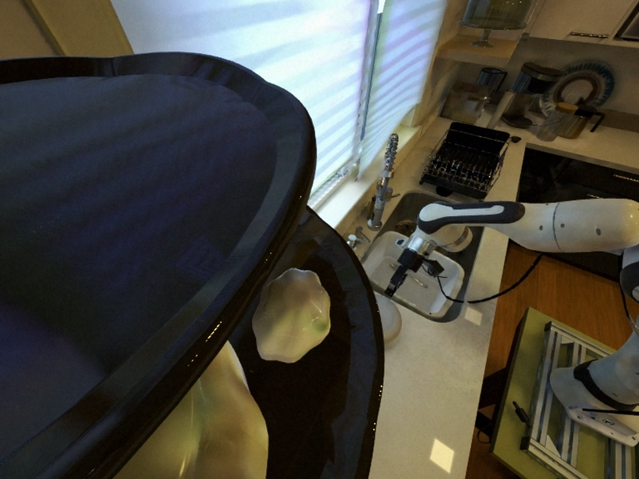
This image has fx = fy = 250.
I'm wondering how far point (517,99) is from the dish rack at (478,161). approximately 0.89 m
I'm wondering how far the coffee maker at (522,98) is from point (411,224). approximately 1.33 m
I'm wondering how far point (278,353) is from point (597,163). approximately 2.33 m
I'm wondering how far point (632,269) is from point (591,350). approximately 0.74 m
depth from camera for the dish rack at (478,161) approximately 1.38 m
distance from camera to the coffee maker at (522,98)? approximately 1.76 m
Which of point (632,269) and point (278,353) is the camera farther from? point (632,269)
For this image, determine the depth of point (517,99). approximately 1.78 m
